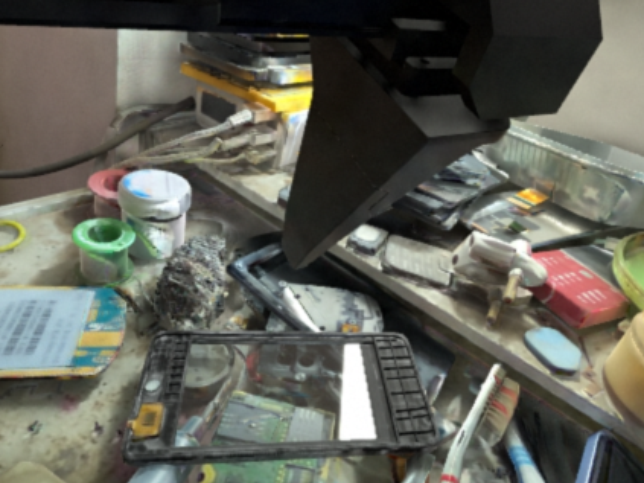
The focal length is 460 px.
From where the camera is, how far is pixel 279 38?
0.322 metres

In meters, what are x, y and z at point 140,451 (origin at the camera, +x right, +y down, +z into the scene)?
(-0.064, 0.075, 0.173)

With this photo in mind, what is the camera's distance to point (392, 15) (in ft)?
0.325

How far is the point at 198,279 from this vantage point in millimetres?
243

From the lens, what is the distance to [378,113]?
0.349 feet

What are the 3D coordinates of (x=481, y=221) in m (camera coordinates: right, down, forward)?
(0.106, -0.013, 0.300)

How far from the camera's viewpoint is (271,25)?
3.54 inches

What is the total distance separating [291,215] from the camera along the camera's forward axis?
14.6 cm

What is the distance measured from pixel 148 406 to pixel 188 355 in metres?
0.028

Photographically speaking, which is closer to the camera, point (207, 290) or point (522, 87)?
point (522, 87)

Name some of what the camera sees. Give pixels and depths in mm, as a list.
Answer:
- clear plastic box (612, 192): 295 mm
- white plug adapter (513, 268): 239 mm

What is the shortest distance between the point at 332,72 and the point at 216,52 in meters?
0.235

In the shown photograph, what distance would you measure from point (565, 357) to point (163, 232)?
0.740ft

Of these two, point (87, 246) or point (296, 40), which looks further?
point (296, 40)

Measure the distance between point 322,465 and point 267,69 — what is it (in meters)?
0.242

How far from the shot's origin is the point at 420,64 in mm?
101

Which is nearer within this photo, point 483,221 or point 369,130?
point 369,130

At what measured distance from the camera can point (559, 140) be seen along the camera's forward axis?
0.430m
